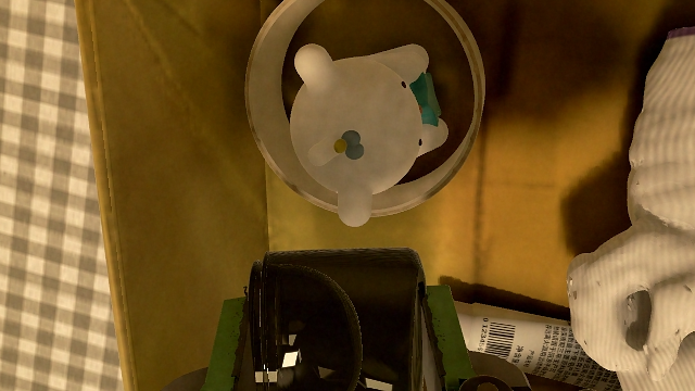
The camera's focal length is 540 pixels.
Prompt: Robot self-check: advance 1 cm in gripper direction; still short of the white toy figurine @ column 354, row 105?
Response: Yes.

